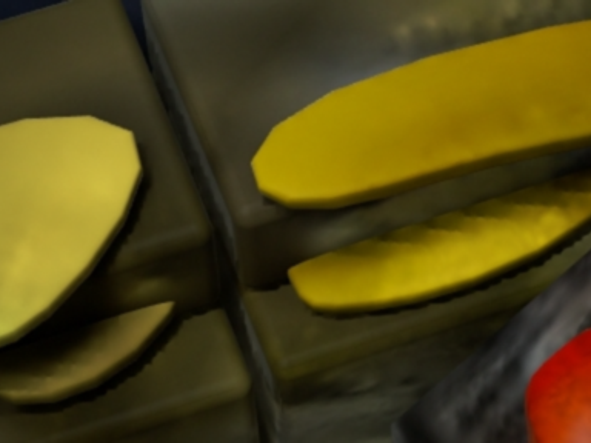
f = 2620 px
how far is the spot at (x=413, y=333) from the spot at (x=243, y=383) in real life
[inches] Number only.

1.5

Guess how far the spot at (x=77, y=389) is from the lens. [inches] Number only.

21.1

depth from camera for the spot at (x=422, y=177)
[inches] Number only.

20.7

